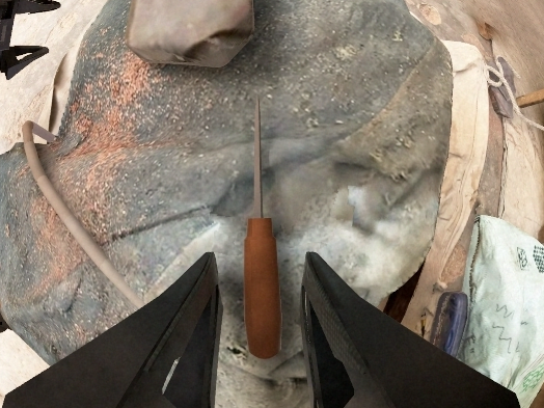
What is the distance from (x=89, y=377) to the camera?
1.21 inches

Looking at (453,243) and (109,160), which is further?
(453,243)

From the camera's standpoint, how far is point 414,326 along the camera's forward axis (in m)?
0.40

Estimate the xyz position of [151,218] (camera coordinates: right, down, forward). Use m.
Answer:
(-0.051, 0.007, 0.105)

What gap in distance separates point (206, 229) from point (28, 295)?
128 millimetres

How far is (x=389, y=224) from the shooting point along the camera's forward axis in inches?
4.57

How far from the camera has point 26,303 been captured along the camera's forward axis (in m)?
0.11

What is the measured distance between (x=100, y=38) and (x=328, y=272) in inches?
6.41

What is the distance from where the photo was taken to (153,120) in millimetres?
124

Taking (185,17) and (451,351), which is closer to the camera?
(185,17)

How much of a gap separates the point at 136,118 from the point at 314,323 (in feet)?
0.42

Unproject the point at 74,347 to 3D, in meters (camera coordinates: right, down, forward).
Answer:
(-0.114, 0.084, 0.111)

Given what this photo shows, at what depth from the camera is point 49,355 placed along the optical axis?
11.0 centimetres

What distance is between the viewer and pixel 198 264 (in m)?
0.08

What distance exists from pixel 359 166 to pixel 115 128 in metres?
0.13

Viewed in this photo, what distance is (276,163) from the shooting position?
0.340ft

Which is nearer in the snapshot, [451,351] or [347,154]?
[347,154]
